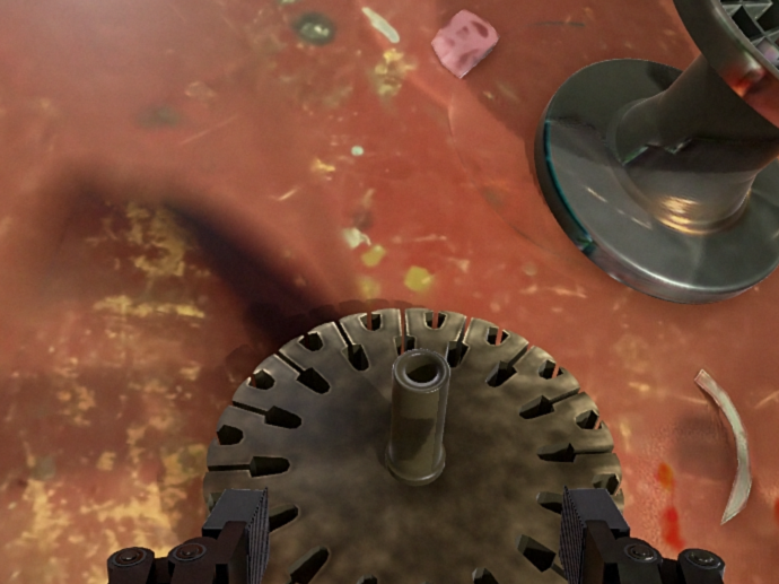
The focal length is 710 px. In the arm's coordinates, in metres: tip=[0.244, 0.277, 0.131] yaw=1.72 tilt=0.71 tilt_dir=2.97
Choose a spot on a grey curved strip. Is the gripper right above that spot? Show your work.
Grey curved strip: pixel (737, 498)
Where the gripper would land: (361, 547)
Gap right in the image ≈ 0.167 m
Gap up in the image ≈ 0.030 m
Image right, in the arm's axes = (cos(yaw), sin(yaw)) = (cos(1.72), sin(1.72)) = (-0.149, 0.989)
Image up, in the arm's axes = (-sin(yaw), cos(yaw)) = (-0.989, -0.149)
Move = gap right × image right + gap up × image up = 0.167 × (-0.149, 0.989) + 0.030 × (-0.989, -0.149) = (-0.055, 0.161) m
New position = tip + move = (0.244, 0.277) + (-0.055, 0.161) = (0.189, 0.438) m
Length of the move = √((-0.055)² + 0.161²) = 0.170 m
Lined up (within 0.02 m)? 0.170 ≥ 0.02, so no
